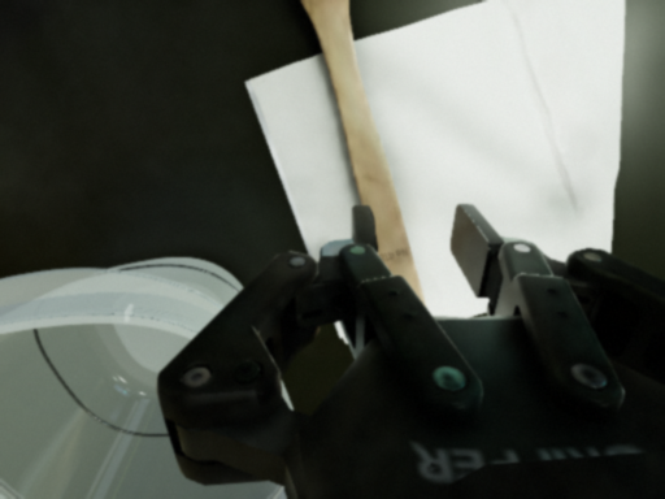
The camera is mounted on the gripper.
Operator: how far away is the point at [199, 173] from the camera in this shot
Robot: 0.207 m.
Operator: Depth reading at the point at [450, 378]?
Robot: 0.072 m.
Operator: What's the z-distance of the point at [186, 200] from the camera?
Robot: 0.214 m.
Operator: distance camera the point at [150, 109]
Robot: 0.192 m.
